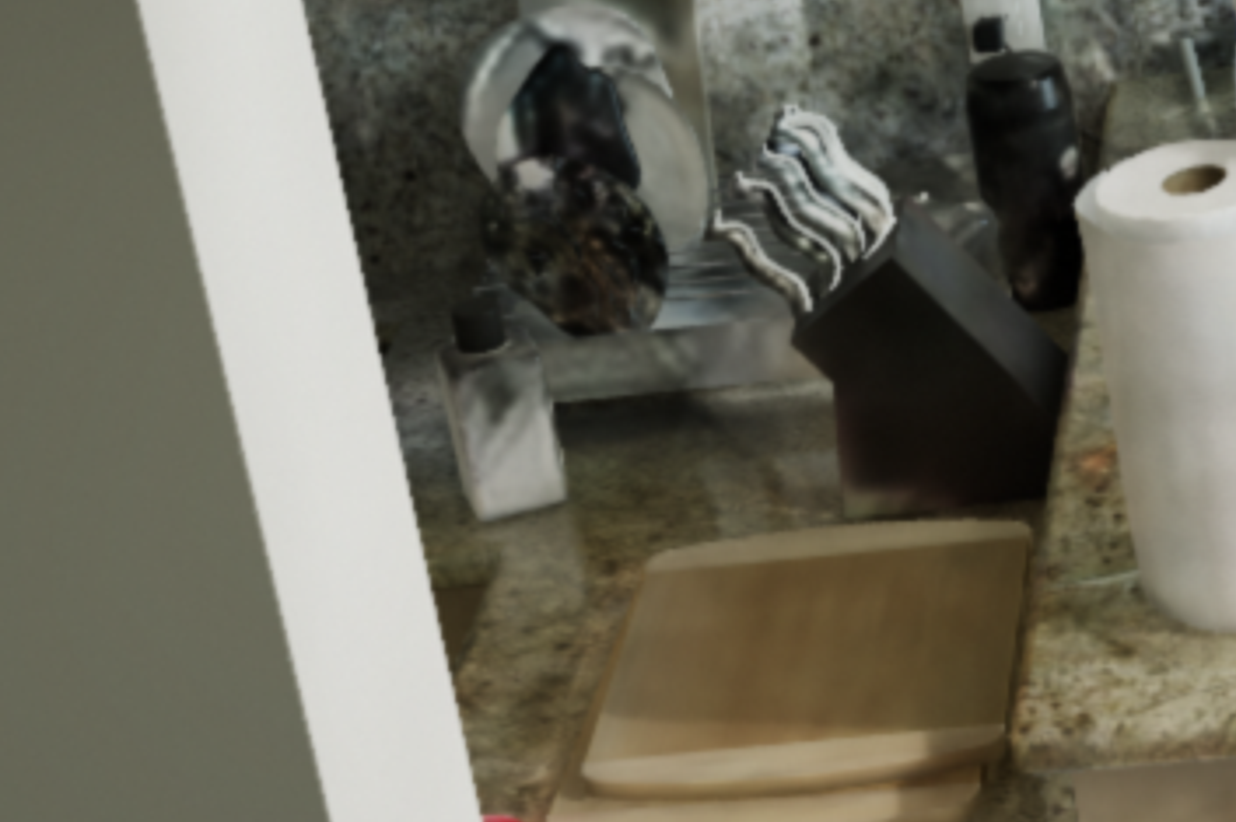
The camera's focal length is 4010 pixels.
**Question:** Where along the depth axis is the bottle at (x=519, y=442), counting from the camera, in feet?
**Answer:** The depth is 11 ft.

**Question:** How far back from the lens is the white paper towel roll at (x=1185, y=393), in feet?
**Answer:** 8 ft from the camera.

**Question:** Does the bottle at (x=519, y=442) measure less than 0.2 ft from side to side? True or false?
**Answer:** false

